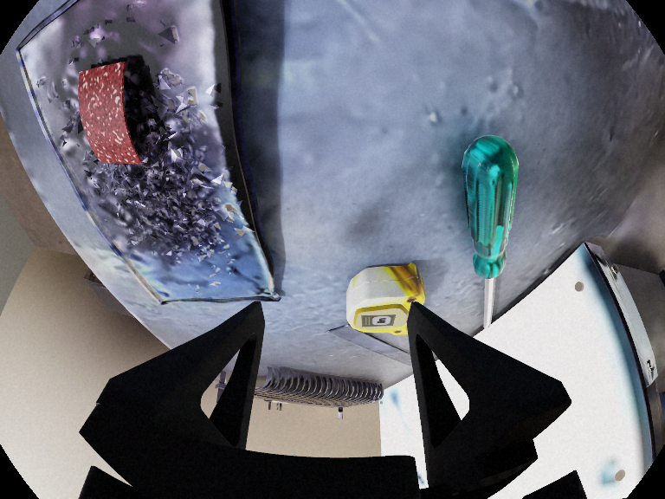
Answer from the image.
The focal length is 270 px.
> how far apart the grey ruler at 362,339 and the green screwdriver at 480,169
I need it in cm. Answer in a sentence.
Going straight from the grey ruler at 362,339 to the green screwdriver at 480,169 covers 21.2 cm.
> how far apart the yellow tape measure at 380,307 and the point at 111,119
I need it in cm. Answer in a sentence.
Going straight from the yellow tape measure at 380,307 to the point at 111,119 covers 16.3 cm.
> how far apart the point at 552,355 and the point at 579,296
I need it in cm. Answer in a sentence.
Going straight from the point at 552,355 to the point at 579,296 covers 5.3 cm.
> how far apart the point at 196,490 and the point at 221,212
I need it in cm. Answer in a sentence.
Going straight from the point at 196,490 to the point at 221,212 covers 11.0 cm.
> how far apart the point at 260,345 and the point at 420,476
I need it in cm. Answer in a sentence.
Going straight from the point at 260,345 to the point at 420,476 covers 38.7 cm.
